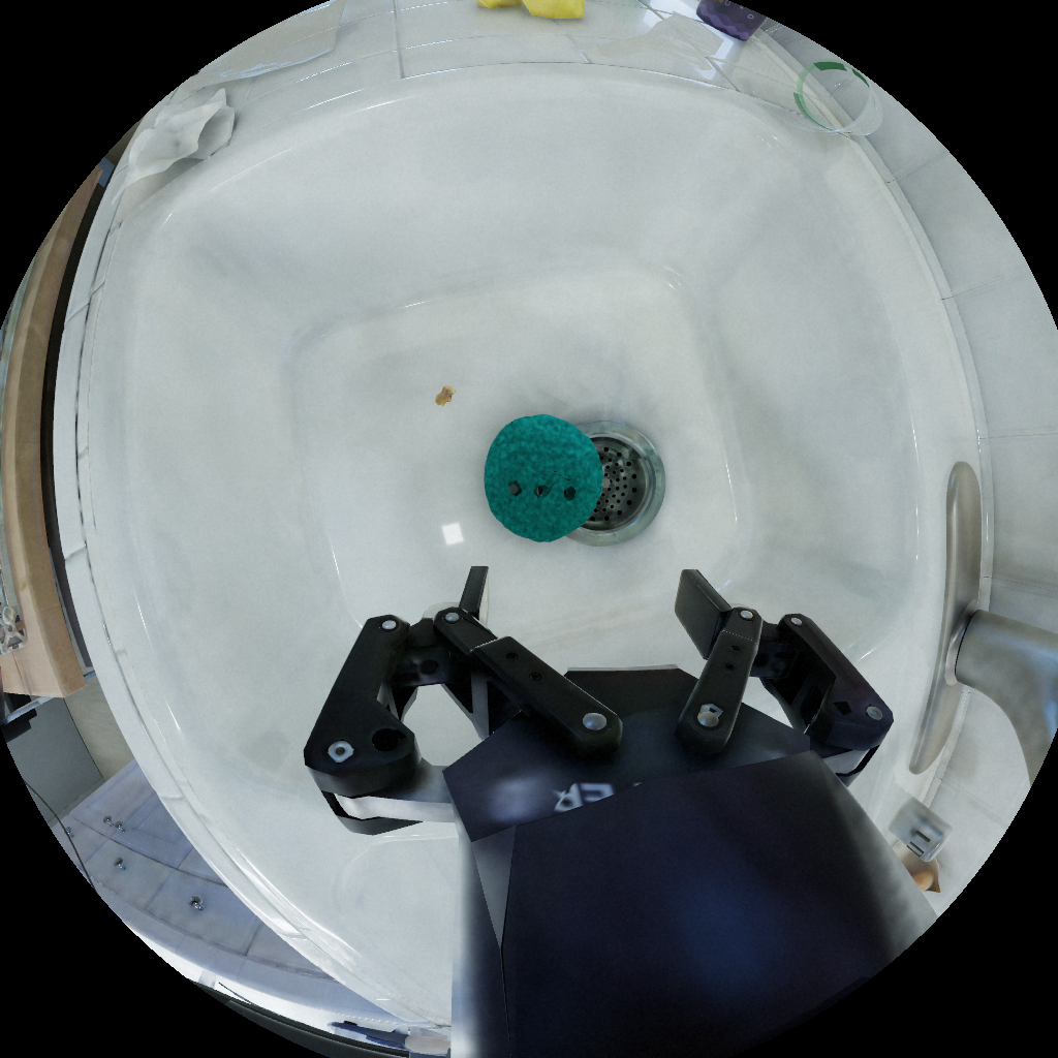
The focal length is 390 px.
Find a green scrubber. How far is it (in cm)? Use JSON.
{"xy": [557, 458], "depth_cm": 28.5}
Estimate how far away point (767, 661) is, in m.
0.110
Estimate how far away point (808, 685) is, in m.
0.091
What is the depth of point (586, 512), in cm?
29.2
